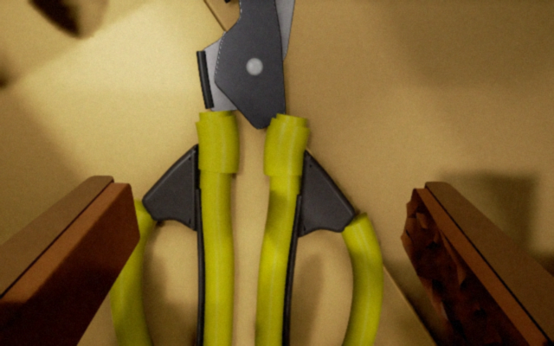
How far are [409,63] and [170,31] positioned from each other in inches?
3.08

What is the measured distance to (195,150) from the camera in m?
0.114

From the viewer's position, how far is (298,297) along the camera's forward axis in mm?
128

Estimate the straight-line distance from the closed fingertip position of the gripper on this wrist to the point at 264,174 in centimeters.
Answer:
5.4

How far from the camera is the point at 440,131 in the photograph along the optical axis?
0.118 metres

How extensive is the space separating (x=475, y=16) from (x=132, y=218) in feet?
0.381

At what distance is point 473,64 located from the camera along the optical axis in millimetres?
114

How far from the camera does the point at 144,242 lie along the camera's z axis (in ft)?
0.406

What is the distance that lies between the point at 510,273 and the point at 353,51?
88 millimetres

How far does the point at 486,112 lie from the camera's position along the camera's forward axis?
117 mm

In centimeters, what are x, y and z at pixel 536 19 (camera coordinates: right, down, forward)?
(8.2, -4.9, 11.1)

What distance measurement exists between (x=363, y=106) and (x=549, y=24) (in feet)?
0.208

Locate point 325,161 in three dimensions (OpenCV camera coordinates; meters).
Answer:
(0.016, -0.004, 0.119)

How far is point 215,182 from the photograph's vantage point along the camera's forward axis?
0.115 metres

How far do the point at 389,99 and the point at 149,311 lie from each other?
0.116 meters

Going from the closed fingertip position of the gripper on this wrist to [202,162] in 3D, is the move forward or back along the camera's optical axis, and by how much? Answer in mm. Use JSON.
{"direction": "forward", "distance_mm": 51}

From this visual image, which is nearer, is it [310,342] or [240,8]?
[240,8]

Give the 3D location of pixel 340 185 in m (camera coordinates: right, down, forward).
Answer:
(0.022, 0.004, 0.121)

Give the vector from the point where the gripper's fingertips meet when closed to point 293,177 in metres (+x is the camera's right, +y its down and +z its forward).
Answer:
(0.007, -0.006, 0.051)

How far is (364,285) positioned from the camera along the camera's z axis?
0.120 metres

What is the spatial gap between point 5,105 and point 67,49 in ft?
0.100

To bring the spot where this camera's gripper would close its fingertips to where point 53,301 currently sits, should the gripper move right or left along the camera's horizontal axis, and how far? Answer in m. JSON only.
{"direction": "left", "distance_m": 0.024}

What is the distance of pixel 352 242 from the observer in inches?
4.65
